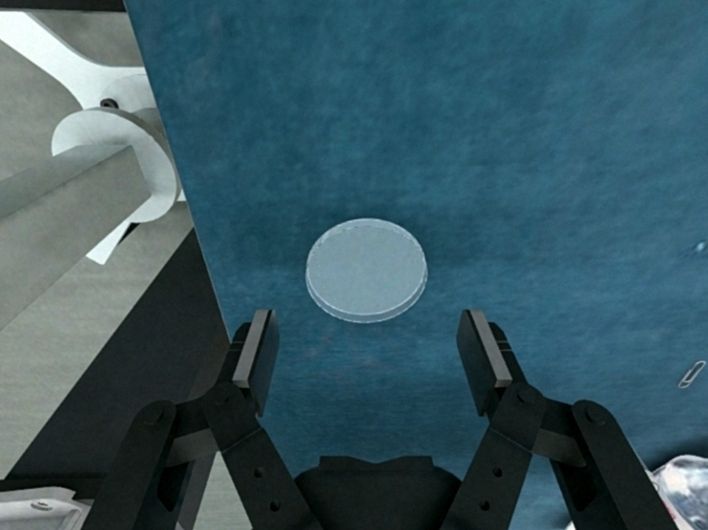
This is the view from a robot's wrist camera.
- By how much does the camera's distance to the spot at pixel (172,234) exceed its distance to the clear round lid at (367,268)? In cm, please. Roughly is fine.
- 83 cm
- is the spot at pixel (333,162) closer than 22 cm to the camera
Reply YES or NO.
- YES
- 30 cm — is the spot at pixel (370,193) closer than that to the camera? Reply YES or NO.
- YES
- Camera distance of the spot at pixel (652,360)? In cm, please. Roughly is fine.
- 23 cm
- the spot at pixel (519,392) vs the spot at pixel (214,188), which is further away
- the spot at pixel (214,188)
- does the spot at pixel (348,50) sit further than 30 cm away from the lens
Reply YES or NO.
- NO
